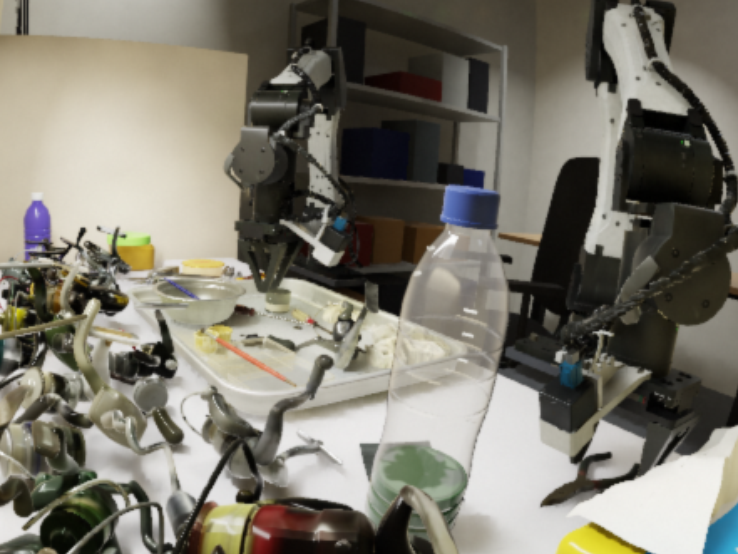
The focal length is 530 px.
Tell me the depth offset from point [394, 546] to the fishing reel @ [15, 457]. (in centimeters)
Estimated 5.4 centimetres.
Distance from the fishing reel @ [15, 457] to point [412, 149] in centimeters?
They're about 246.2 centimetres apart.
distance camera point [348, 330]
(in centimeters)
Its depth is about 60.6 centimetres.
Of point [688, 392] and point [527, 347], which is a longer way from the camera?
point [527, 347]
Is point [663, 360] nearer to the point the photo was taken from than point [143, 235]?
yes
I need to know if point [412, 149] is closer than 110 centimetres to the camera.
no
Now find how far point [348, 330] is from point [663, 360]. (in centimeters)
35.3 centimetres
